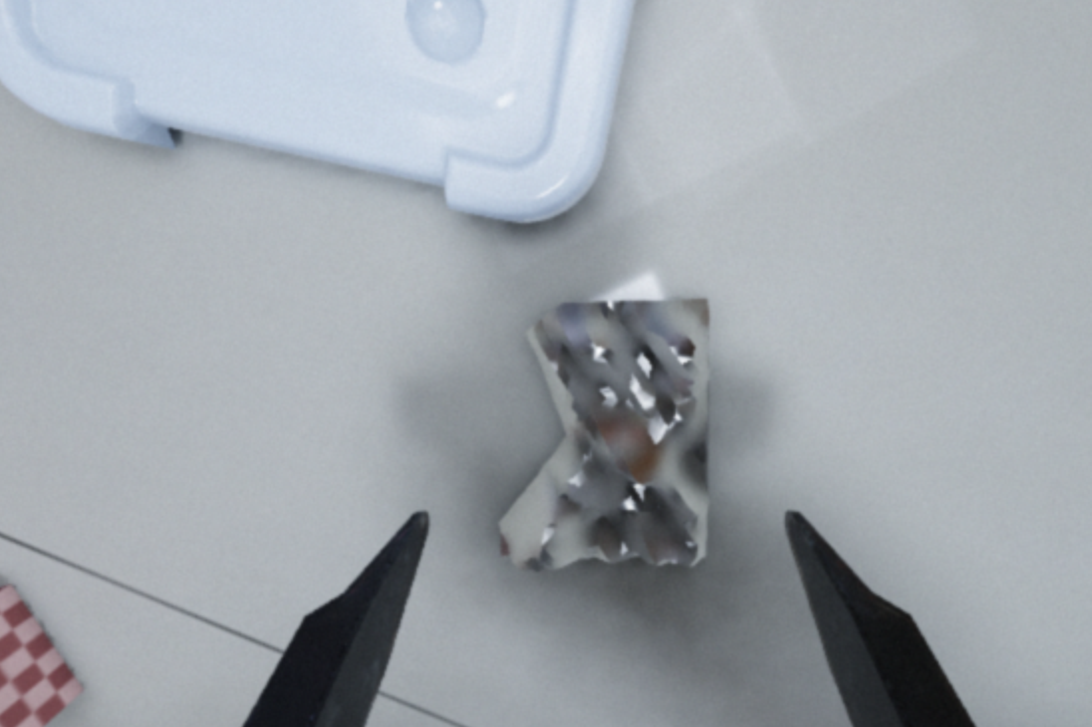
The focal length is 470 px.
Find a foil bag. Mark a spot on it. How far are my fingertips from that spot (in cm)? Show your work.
Where the fingertips would meet: pixel (606, 486), depth ~ 14.2 cm
Foil bag: pixel (632, 488), depth ~ 19.0 cm
Forward = object depth - fingertip depth = 19.0 - 14.2 = 4.8 cm
Right of the fingertips ~ 1.1 cm
Down from the fingertips ~ 1.8 cm
Total distance = sqrt(forward**2 + right**2 + down**2) = sqrt(4.8**2 + 1.1**2 + 1.8**2) = 5.2 cm
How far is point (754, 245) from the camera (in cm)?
17.3
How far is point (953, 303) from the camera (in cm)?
17.8
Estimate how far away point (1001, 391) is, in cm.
18.6
